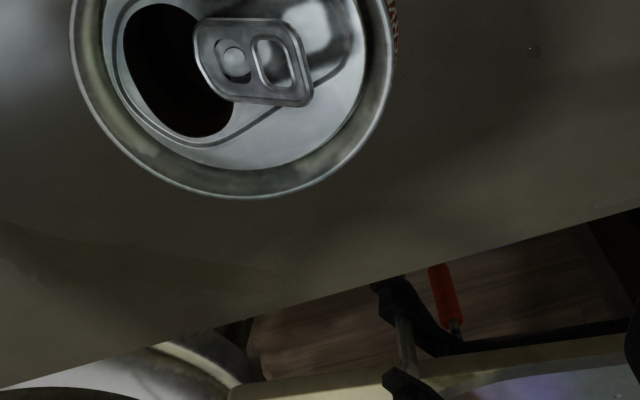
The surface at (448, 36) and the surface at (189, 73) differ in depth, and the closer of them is the surface at (189, 73).
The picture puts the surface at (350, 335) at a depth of 63.0 inches.
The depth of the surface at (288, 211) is 11.3 inches.
